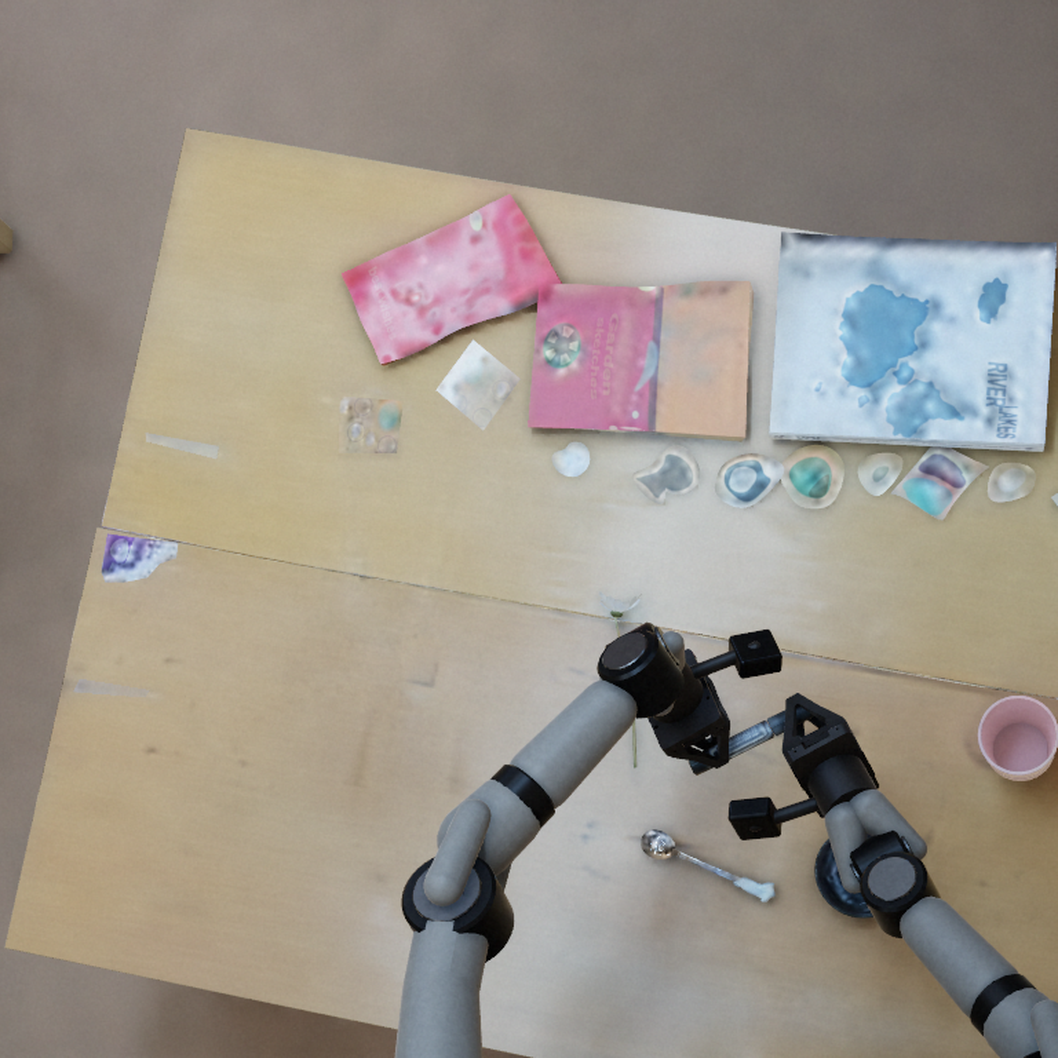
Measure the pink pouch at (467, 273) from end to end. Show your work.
True size ~ 20.5 cm
Opposite edges: (362, 324), (538, 240)
Apparent size = sqrt((538 - 362)**2 + (324 - 240)**2) = 195 px
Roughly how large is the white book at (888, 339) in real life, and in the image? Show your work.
True size ~ 27.6 cm
Opposite edges: (775, 334), (1051, 347)
Apparent size = sqrt((1051 - 775)**2 + (347 - 334)**2) = 276 px
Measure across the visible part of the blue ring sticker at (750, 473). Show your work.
True size ~ 6.5 cm
Opposite edges: (723, 501), (768, 456)
Apparent size = sqrt((768 - 723)**2 + (501 - 456)**2) = 64 px
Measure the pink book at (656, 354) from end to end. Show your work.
True size ~ 22.2 cm
Opposite edges: (534, 346), (748, 361)
Apparent size = sqrt((748 - 534)**2 + (361 - 346)**2) = 215 px
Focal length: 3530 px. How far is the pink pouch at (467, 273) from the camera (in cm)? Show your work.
Depth = focal length * true size / apparent size = 3530 * 20.5 / 195 = 371.1 cm
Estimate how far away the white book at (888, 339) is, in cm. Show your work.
Depth = focal length * true size / apparent size = 3530 * 27.6 / 276 = 353.0 cm
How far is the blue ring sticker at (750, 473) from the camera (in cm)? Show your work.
Depth = focal length * true size / apparent size = 3530 * 6.5 / 64 = 358.5 cm
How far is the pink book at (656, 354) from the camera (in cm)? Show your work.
Depth = focal length * true size / apparent size = 3530 * 22.2 / 215 = 364.5 cm
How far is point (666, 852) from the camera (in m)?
3.569
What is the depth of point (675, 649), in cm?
327.8
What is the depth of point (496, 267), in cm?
370.7
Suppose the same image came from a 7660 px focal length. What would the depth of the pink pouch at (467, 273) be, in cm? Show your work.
Depth = focal length * true size / apparent size = 7660 * 20.5 / 195 = 805.3 cm
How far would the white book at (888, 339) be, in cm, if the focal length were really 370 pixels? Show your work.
Depth = focal length * true size / apparent size = 370 * 27.6 / 276 = 37.0 cm
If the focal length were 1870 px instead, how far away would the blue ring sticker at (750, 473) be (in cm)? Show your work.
Depth = focal length * true size / apparent size = 1870 * 6.5 / 64 = 189.9 cm
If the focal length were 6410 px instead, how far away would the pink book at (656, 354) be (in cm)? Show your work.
Depth = focal length * true size / apparent size = 6410 * 22.2 / 215 = 661.9 cm
